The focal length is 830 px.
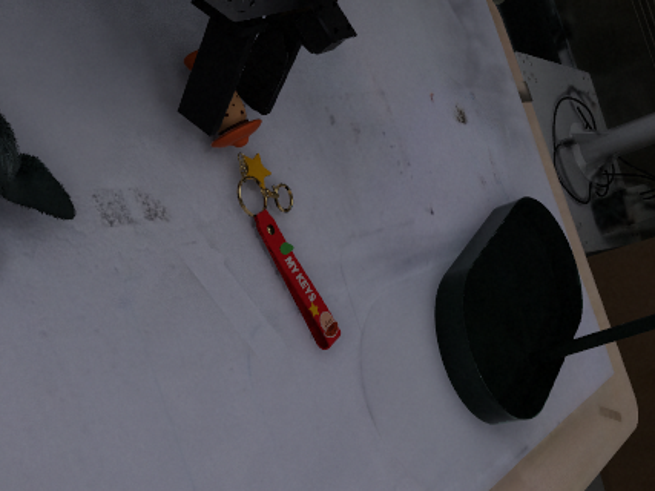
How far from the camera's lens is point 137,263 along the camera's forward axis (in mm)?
493

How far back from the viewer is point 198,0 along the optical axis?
1.506 ft

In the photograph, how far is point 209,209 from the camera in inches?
21.74

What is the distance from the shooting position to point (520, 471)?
2.637ft

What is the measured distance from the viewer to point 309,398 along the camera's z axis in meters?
0.573

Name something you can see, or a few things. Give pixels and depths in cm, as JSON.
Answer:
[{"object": "cowboy keychain", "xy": [292, 267], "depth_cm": 58.6}, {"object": "dark oval tray", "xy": [503, 365], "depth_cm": 79.4}]

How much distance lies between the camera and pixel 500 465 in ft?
2.427

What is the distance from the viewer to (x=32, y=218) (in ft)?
1.470

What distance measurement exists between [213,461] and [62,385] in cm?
10.8

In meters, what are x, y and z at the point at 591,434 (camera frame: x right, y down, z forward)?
(0.303, 0.217, 0.950)

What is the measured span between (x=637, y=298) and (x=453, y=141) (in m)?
1.616

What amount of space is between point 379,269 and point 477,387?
0.133m

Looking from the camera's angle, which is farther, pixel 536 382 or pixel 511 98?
pixel 511 98

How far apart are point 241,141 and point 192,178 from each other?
42mm

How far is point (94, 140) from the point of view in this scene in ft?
1.625

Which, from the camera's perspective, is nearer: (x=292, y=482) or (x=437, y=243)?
(x=292, y=482)

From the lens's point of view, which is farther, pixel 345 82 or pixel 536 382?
pixel 536 382

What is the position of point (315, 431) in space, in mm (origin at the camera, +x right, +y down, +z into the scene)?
(-8, 127, 568)
